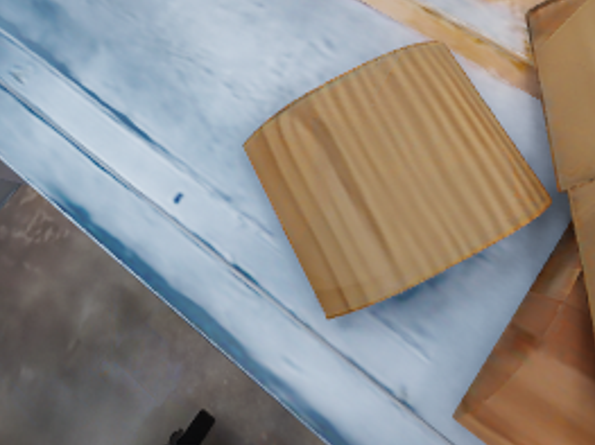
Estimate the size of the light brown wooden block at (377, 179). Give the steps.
Actual size ≈ 12.0 cm
Edges: (283, 227), (497, 120)
Apparent size = √((497 − 283)² + (227 − 120)²) = 239 px
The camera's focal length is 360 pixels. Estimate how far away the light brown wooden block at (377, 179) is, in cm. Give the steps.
Depth = focal length × actual size / apparent size = 360 × 12.0 / 239 = 18.1 cm
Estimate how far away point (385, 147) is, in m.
0.165
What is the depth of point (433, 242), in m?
0.155
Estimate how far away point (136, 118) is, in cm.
21.5
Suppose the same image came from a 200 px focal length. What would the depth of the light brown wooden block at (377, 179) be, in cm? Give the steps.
Depth = focal length × actual size / apparent size = 200 × 12.0 / 239 = 10.0 cm
